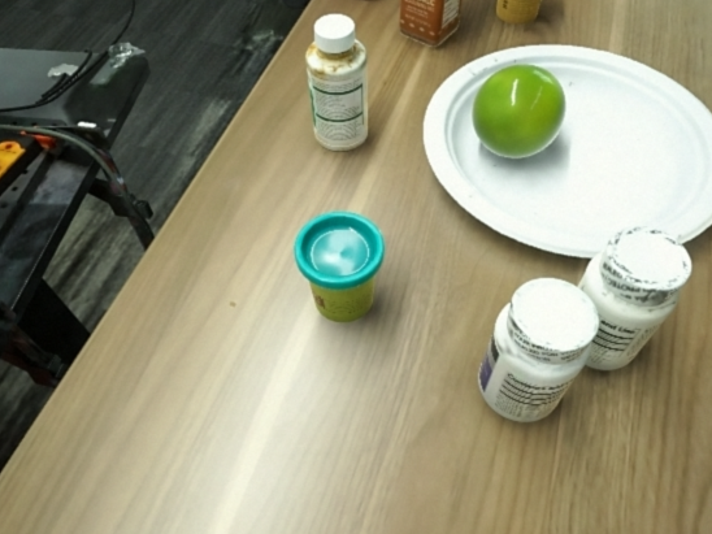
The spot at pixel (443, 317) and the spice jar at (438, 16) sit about 27.6 cm from each other.
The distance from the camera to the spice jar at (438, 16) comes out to 48.8 cm.
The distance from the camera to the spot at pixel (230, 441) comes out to 31.8 cm.
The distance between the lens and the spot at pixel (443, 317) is 35.8 cm.
